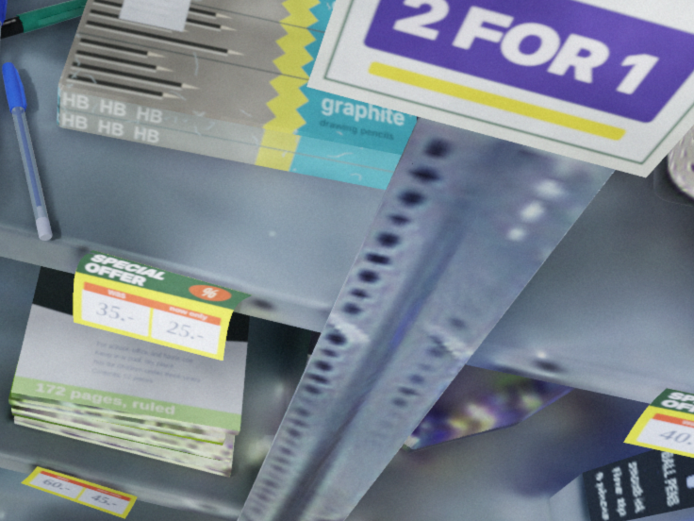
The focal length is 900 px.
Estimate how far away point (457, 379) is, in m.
0.951
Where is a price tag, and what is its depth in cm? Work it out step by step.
Pixel: (144, 296)
Edge pixels: (73, 283), (227, 325)
Size in the image = sqrt((227 - 73)^2 + (325 - 283)^2) = 160 px
Actual size: about 9.8 cm
Depth = focal length * actual size / size in the image = 900 * 9.8 / 160 = 55.1 cm
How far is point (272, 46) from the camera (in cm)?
60.5
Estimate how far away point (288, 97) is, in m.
0.581
